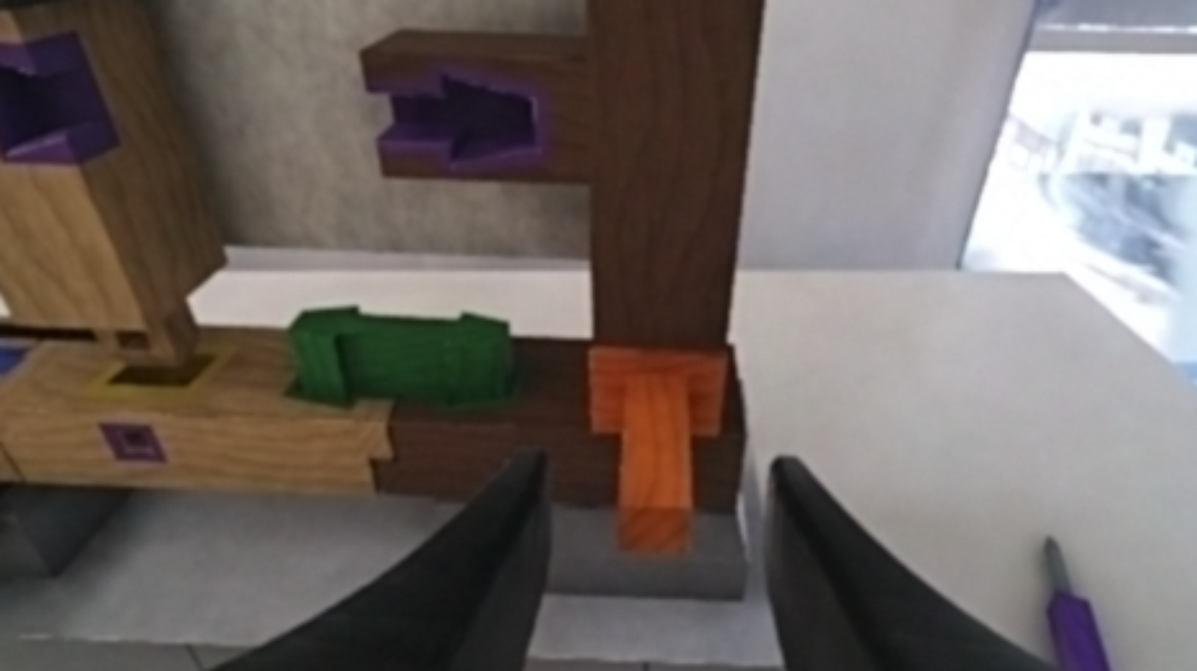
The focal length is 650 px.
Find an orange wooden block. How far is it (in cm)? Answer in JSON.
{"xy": [649, 516], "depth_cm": 11.5}
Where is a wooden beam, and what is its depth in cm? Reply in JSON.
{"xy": [242, 411], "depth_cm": 15.6}
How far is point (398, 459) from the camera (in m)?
0.160
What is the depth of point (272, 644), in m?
0.063
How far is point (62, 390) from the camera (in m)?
0.160
